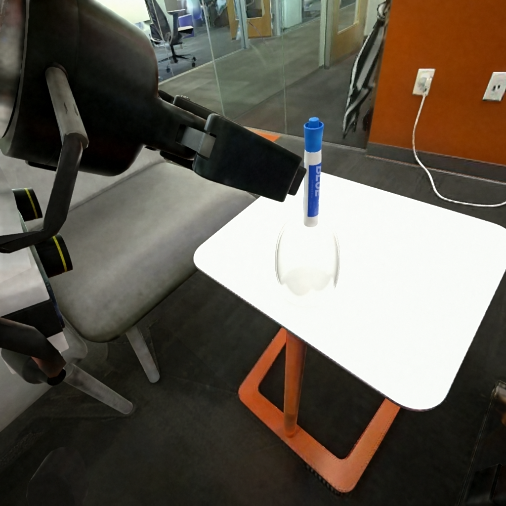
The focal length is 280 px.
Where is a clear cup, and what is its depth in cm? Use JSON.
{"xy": [299, 247], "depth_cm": 32.8}
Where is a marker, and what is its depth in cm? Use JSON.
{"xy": [308, 206], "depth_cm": 31.4}
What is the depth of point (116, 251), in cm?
80.3
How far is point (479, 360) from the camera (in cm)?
90.6
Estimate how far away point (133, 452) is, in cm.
84.3
